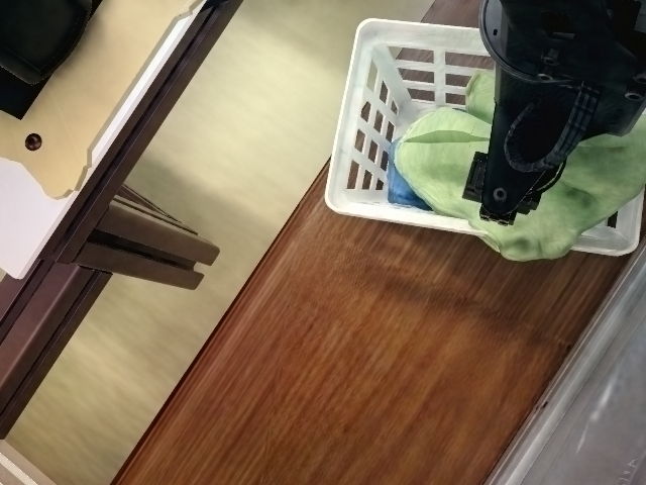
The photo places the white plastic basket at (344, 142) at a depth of 37.5 centimeters.
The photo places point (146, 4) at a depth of 35.7 centimeters.
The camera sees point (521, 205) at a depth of 26.7 centimeters.
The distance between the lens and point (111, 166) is 39.9 centimeters.
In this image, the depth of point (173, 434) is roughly 42.8 centimeters.
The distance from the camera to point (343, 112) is 36.8 centimeters.
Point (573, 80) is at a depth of 20.9 centimeters.
